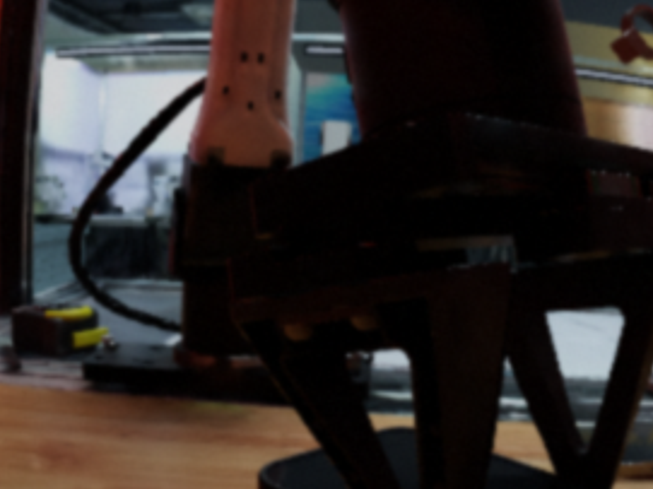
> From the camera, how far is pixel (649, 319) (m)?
0.186 m
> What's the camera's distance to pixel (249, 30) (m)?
0.427 m
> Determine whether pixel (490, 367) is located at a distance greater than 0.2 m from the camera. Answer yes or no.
no
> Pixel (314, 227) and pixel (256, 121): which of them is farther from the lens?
pixel (256, 121)
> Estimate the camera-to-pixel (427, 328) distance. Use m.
0.140 m
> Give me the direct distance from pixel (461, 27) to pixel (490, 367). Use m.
0.078 m
